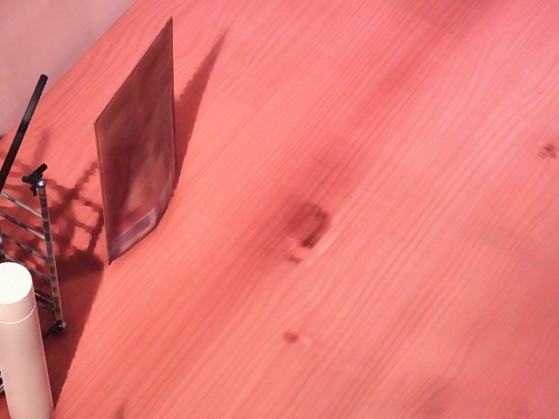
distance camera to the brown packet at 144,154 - 1126 millimetres
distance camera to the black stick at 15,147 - 980 millimetres
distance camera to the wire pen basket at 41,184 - 1013 millimetres
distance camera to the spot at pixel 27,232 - 1190 millimetres
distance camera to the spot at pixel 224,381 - 1126 millimetres
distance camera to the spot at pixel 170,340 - 1143 millimetres
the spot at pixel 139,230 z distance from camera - 1177 millimetres
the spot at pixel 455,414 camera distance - 1116 millimetres
